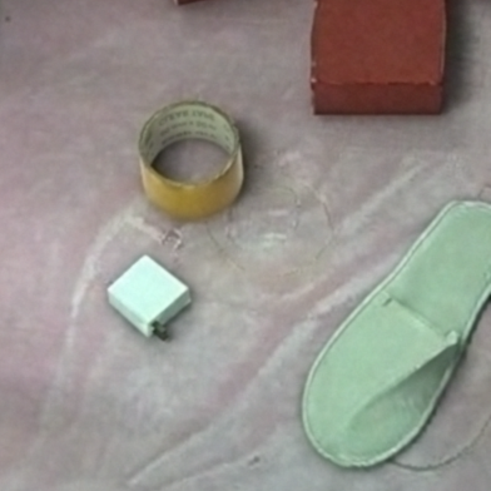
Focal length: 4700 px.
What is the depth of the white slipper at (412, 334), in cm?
412.3
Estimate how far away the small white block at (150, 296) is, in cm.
411.2
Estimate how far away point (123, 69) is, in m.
4.226
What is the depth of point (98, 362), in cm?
408.0
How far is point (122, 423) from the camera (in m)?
4.047
